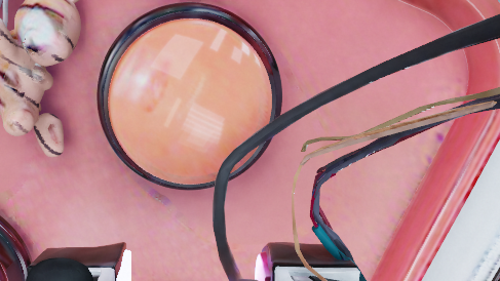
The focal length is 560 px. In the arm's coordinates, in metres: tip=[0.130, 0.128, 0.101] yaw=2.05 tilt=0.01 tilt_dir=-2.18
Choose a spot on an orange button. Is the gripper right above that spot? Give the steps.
Orange button: at (192, 83)
Where the gripper would land: (191, 200)
Error right in the image: about 0.000 m
Error up in the image: about 0.063 m
Image right, in the arm's axes = (cos(yaw), sin(yaw)) = (cos(2.05), sin(2.05)) = (-0.461, 0.887)
Image up, in the arm's axes = (-sin(yaw), cos(yaw)) = (-0.887, -0.461)
Move = error right * image right + error up * image up = 0.000 * (-0.461, 0.887) + 0.063 * (-0.887, -0.461) = (-0.056, -0.029) m
Goal = tip + move = (0.130, 0.128) + (-0.056, -0.029) = (0.074, 0.099) m
Distance to move = sqrt((-0.056)^2 + (-0.029)^2) = 0.063 m
Lined up (within 0.02 m)? 0.063 >= 0.02, so no
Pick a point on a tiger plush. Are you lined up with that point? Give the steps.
Tiger plush: at (26, 50)
Where the gripper would land: (191, 200)
Error right in the image: about -0.071 m
Error up in the image: about 0.075 m
Image right, in the arm's axes = (cos(yaw), sin(yaw)) = (cos(2.05), sin(2.05)) = (-0.461, 0.887)
Image up, in the arm's axes = (-sin(yaw), cos(yaw)) = (-0.887, -0.461)
Move = error right * image right + error up * image up = -0.071 * (-0.461, 0.887) + 0.075 * (-0.887, -0.461) = (-0.034, -0.098) m
Goal = tip + move = (0.130, 0.128) + (-0.034, -0.098) = (0.096, 0.030) m
Distance to move = sqrt((-0.034)^2 + (-0.098)^2) = 0.104 m
Lined up (within 0.02 m)? 0.104 >= 0.02, so no
